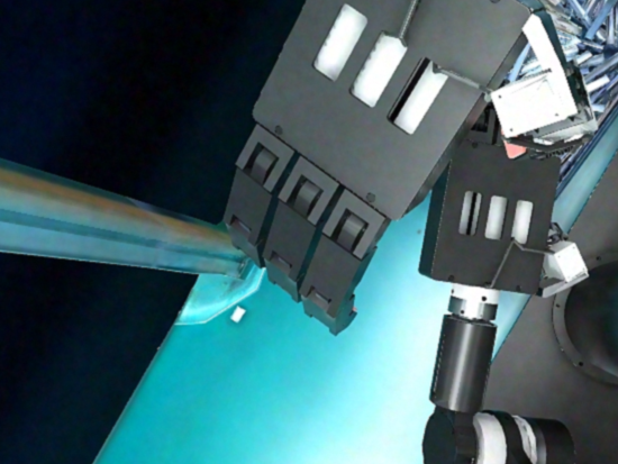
> Along the optical axis, what's the offset from pixel [550, 80] to pixel [402, 253], in centimetres?
Approximately 60.8 cm.
> Relative to the camera, is pixel [154, 251] farther off than pixel [129, 111]? True or false?
False.
> How much distance separates the camera from pixel [99, 293], in centimetres?
Approximately 105.1 cm.
> Find the depth of pixel [41, 428]. Give it in centimetres.
Approximately 105.1 cm.
